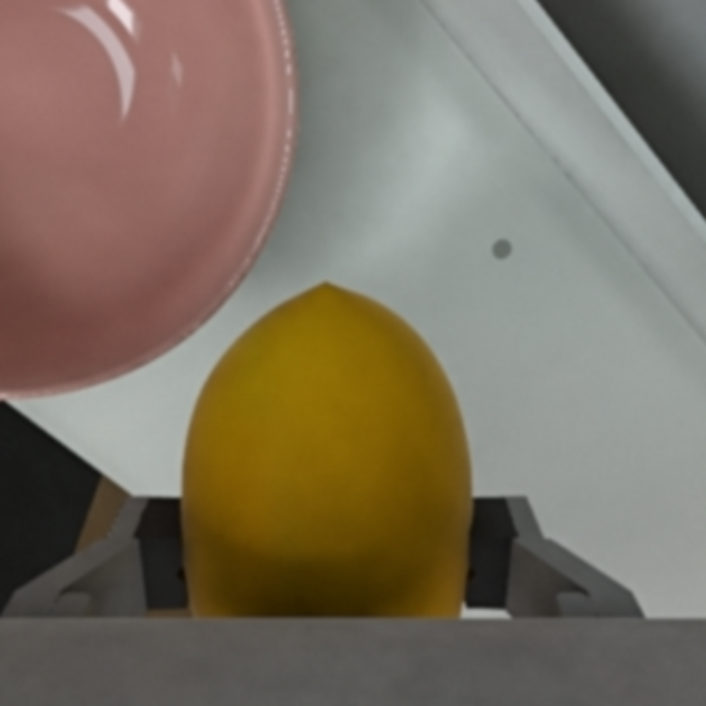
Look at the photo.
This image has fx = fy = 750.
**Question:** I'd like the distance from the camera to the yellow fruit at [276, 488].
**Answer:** 5in.

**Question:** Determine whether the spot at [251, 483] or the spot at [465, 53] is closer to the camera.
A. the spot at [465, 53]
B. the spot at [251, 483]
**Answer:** B

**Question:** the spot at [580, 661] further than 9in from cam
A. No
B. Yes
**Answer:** A

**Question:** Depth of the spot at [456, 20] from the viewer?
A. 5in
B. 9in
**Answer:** B

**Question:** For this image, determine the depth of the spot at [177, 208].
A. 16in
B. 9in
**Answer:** B

